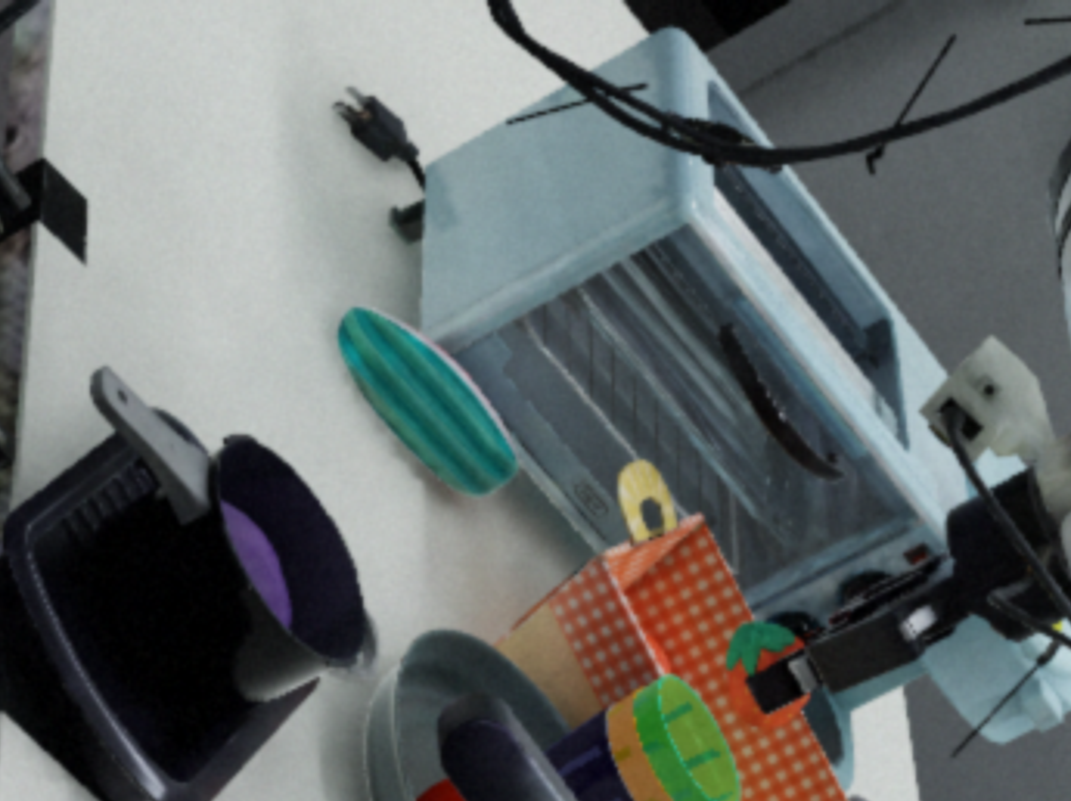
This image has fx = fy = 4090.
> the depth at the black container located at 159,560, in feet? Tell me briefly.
Roughly 6.0 feet.
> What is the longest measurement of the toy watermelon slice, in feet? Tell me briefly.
Roughly 0.4 feet at its longest.
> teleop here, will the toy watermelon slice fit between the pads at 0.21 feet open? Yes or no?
Yes
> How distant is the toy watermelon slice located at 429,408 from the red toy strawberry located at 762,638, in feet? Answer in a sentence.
It's about 0.9 feet.
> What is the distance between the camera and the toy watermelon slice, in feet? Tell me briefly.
Approximately 7.3 feet.
